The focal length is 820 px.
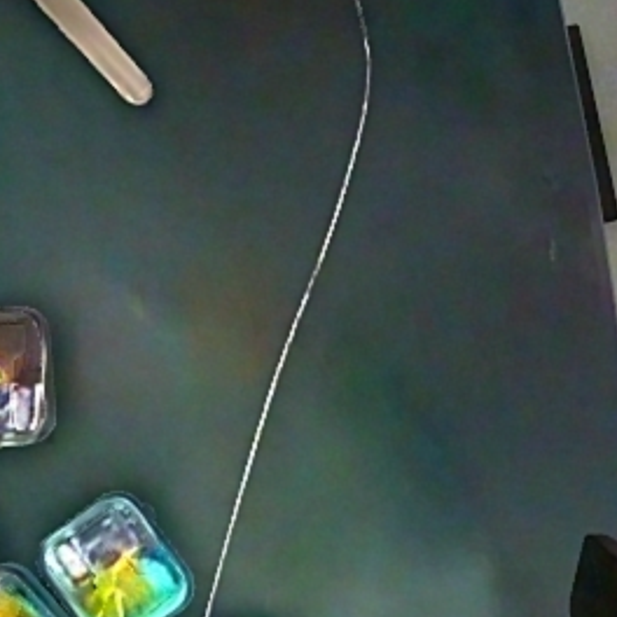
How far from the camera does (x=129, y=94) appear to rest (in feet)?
0.88

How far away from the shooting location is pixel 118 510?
0.25 metres

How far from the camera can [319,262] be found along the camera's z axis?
0.879 feet

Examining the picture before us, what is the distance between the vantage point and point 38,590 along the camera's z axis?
0.25 m

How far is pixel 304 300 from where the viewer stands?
0.873ft

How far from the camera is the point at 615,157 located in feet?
2.69

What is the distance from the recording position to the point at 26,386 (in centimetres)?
25.4

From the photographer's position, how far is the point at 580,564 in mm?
113

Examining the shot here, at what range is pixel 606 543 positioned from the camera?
0.11 metres
